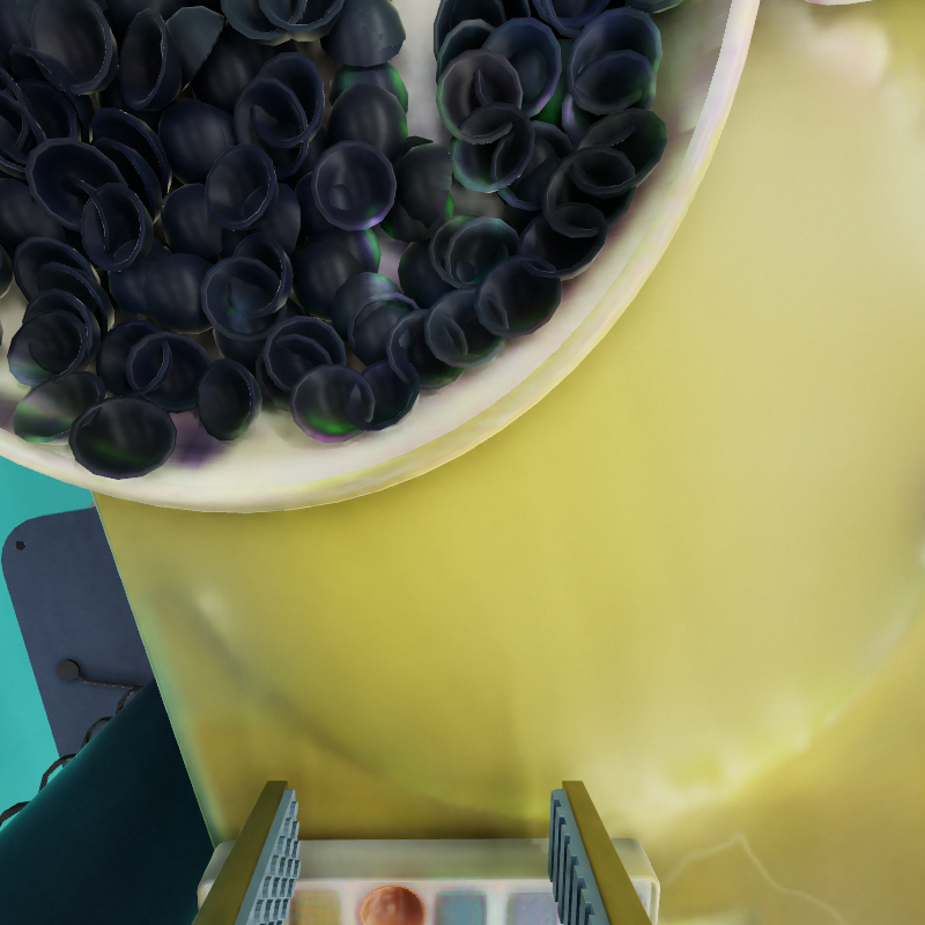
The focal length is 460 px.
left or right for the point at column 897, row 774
Right.
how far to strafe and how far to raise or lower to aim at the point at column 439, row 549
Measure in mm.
4 mm right, then 63 mm up.
